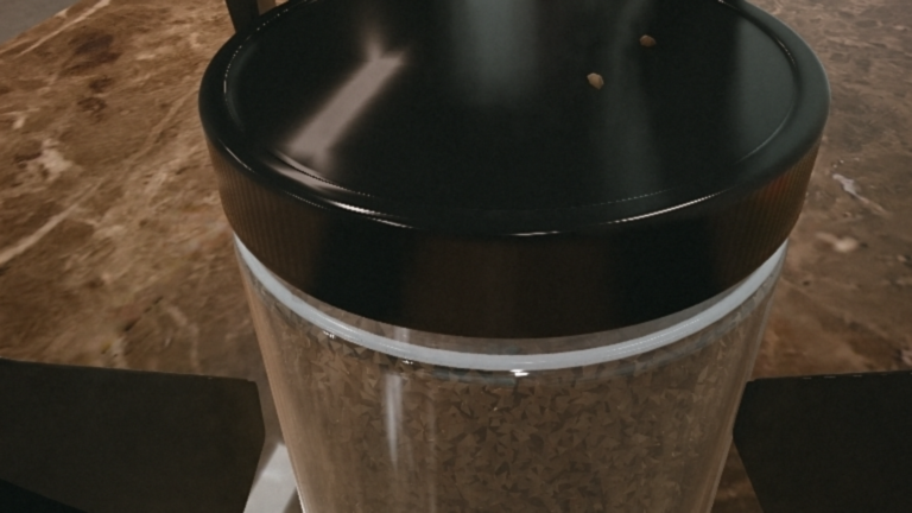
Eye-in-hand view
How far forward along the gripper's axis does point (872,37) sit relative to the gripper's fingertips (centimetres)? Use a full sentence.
To be level with point (872,37), the gripper must still advance 24.0 centimeters.
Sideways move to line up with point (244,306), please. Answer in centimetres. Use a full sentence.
The side offset from the fingertips to point (244,306) works out to 6.3 centimeters left.
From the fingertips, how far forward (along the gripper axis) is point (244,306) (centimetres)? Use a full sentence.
Counting only the direction the gripper points, point (244,306) is ahead of the jaw tips by 7.9 centimeters.
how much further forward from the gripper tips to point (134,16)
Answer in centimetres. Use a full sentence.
Measured along the approach axis, the fingertips are short of point (134,16) by 29.1 centimeters.
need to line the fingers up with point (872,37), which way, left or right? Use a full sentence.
Relative to the end effector, point (872,37) falls on the right.
